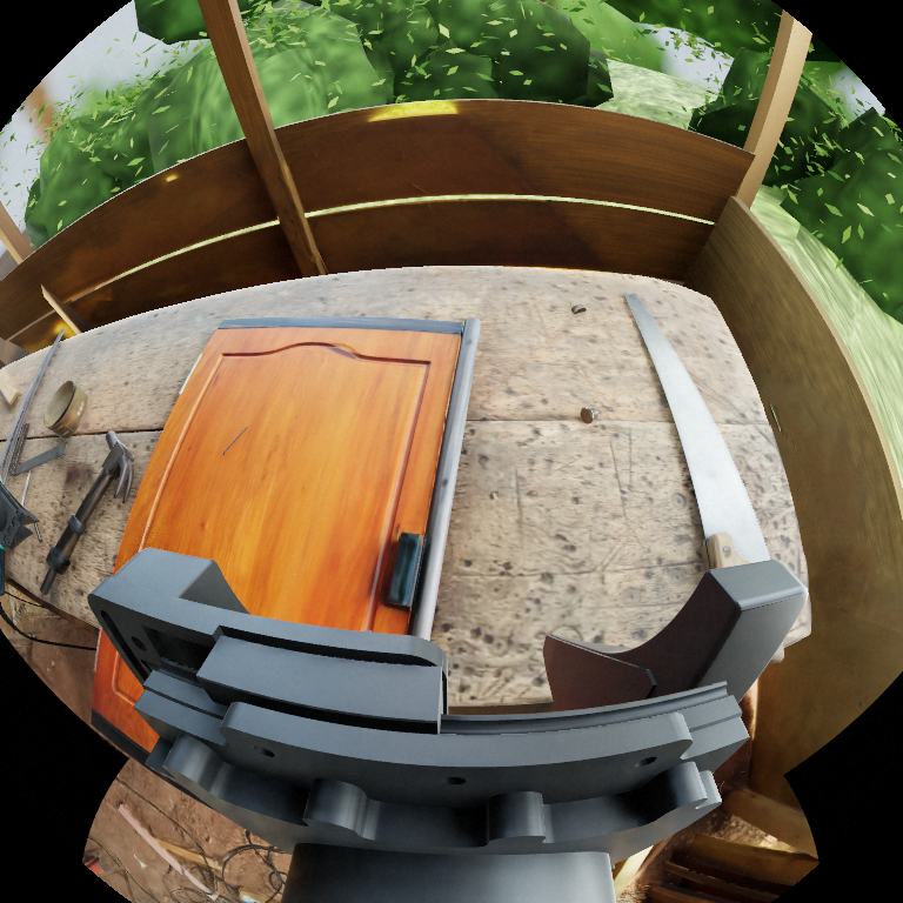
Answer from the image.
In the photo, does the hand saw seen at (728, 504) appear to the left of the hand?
No.
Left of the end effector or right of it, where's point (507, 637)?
Right.
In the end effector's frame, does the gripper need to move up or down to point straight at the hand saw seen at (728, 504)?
Down.
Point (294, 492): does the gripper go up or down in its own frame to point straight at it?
Down.
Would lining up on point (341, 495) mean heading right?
No.
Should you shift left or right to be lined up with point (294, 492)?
Left.
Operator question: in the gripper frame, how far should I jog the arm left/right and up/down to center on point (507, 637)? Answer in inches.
Right: 1.8 in, down: 6.5 in.
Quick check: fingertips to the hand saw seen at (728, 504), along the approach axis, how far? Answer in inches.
9.1 in.
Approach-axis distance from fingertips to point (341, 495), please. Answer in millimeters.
241 mm.
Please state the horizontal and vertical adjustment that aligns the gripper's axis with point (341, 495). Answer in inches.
Left: 5.2 in, down: 2.2 in.
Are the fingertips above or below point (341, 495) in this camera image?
Below.
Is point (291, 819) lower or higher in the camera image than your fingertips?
Lower.
